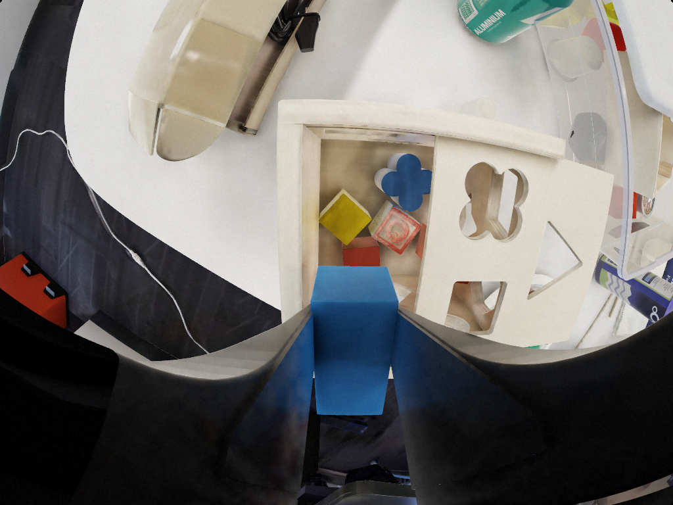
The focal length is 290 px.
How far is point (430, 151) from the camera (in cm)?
22.9
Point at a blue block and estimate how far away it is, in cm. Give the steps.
Location: (358, 384)
Edge pixels: (313, 340), (394, 340)
Size in the image = 394 - 313 = 81 px
Real size ≈ 2.8 cm
Distance = focal length * real size / size in the image = 290 * 2.8 / 81 = 10.0 cm
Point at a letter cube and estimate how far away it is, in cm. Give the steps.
Location: (388, 223)
Edge pixels: (383, 243), (405, 211)
Size in the image = sqrt((405 - 383)^2 + (243 - 211)^2) = 39 px
Real size ≈ 3.2 cm
Distance = focal length * real size / size in the image = 290 * 3.2 / 39 = 23.8 cm
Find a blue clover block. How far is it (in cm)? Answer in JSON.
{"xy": [401, 174], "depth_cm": 19.8}
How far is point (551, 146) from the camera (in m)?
0.106
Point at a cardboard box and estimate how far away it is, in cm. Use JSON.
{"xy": [226, 41], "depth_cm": 11.8}
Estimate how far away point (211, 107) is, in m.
0.134
